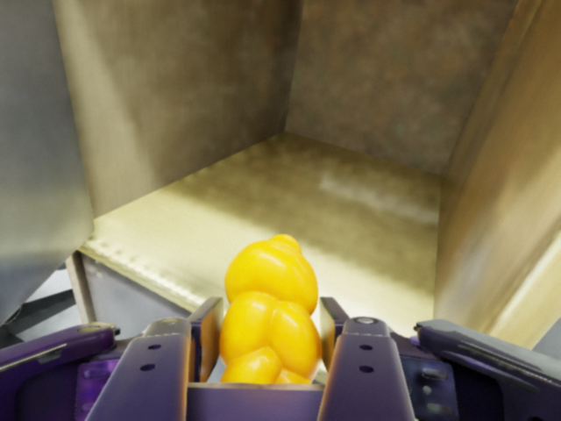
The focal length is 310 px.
Operator: Depth estimate for point [202, 110], please. (in cm)
Robot: Roughly 32.2 cm.
Operator: Depth of point [37, 257] from the viewer, in cm?
Robot: Roughly 17.6 cm.
Operator: How far apart are point [202, 110] and point [349, 68] in real space, point to point, in cm?
Robot: Roughly 24.4 cm.
Operator: I need to know: is point [399, 1] over 60 cm from the camera?
Robot: No.
Operator: How far does the camera sit from point [170, 213], in cm?
Robot: Roughly 27.0 cm.
Operator: Tell me the distance between point [37, 257] and point [399, 1]. (in cm)
Robot: Roughly 46.4 cm.
Operator: When you look at this picture and think about how far things are from the camera, which would you say is nearer, point [198, 116] or point [349, 68]?
Robot: Point [198, 116].
Operator: Give me the range from the camera to point [5, 141]. (in cm)
Robot: Roughly 14.5 cm.
